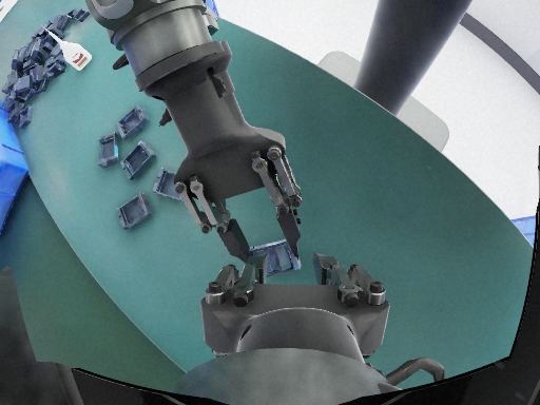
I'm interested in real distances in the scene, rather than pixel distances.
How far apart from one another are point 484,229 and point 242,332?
337mm

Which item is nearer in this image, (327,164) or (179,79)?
(179,79)

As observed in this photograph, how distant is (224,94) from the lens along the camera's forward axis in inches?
6.57

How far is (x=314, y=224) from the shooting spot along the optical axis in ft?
0.97

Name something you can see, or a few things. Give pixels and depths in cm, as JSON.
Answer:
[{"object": "white glue bottle", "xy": [75, 54], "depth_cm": 34.5}]

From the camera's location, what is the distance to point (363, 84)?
1.645 feet

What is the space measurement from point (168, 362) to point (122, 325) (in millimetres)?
84

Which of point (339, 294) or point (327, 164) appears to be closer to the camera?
point (339, 294)

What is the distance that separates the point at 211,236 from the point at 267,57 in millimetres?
251

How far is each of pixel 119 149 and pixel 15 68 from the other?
17.70 inches

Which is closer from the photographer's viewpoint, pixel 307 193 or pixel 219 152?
pixel 219 152

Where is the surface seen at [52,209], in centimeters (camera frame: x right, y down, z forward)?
(-36.1, 1.1, 34.4)

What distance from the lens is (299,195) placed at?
209 millimetres

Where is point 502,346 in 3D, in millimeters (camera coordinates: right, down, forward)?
(330, 204, 241)

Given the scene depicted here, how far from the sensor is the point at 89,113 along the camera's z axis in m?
0.36

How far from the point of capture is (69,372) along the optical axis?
13 mm

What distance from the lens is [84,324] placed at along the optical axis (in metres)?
0.32

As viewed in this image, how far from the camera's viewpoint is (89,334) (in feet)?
1.05
